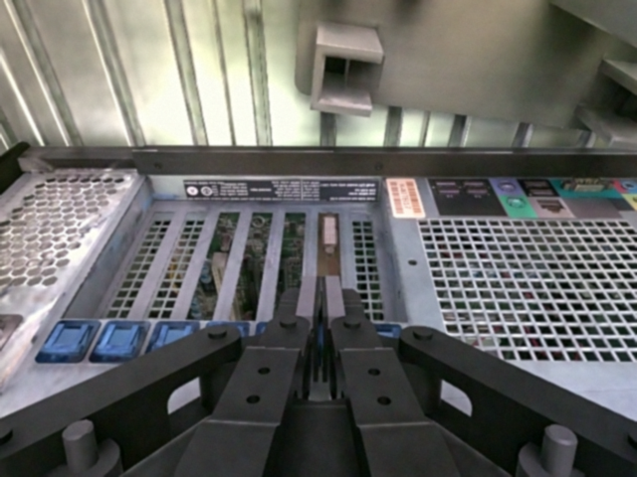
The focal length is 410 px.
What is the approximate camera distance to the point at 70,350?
0.510 feet

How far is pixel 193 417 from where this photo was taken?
10.6cm

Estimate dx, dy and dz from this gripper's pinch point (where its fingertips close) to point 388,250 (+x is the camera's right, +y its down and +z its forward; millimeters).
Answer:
(37, -19, 72)

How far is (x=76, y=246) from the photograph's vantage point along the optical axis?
0.683 feet

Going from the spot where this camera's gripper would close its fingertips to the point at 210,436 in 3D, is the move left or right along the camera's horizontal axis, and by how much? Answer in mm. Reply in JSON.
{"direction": "left", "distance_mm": 17}

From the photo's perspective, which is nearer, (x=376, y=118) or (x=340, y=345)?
(x=340, y=345)

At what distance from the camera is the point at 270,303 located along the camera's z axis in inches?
7.92

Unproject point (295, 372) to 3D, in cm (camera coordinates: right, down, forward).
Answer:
(-0.5, 2.7, 8.5)

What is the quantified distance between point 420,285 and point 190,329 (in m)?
0.099

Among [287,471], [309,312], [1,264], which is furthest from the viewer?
[1,264]

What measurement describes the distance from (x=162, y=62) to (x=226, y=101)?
3.9 centimetres

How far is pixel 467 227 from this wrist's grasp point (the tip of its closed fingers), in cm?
10.4

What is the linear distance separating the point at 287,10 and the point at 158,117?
10.0 centimetres

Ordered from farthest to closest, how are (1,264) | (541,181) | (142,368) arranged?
(541,181) → (1,264) → (142,368)

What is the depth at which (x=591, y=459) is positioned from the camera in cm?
7.2

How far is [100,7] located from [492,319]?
331mm

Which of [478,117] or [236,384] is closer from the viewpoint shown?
[236,384]

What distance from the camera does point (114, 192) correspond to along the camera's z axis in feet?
0.804

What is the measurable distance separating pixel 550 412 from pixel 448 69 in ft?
0.626

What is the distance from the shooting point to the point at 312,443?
0.072 m

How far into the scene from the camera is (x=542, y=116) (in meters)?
0.238

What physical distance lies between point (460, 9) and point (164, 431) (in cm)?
21.7

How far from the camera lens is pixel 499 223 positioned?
8.58 inches

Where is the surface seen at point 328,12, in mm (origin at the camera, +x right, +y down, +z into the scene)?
(5, -112, 205)

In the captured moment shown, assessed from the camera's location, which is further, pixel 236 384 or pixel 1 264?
pixel 1 264

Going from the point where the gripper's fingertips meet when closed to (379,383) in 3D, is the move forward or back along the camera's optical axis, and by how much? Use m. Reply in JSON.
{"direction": "back", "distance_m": 0.073}

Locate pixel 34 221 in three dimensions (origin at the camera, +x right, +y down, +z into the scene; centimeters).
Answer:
(-15.4, -0.9, 22.4)
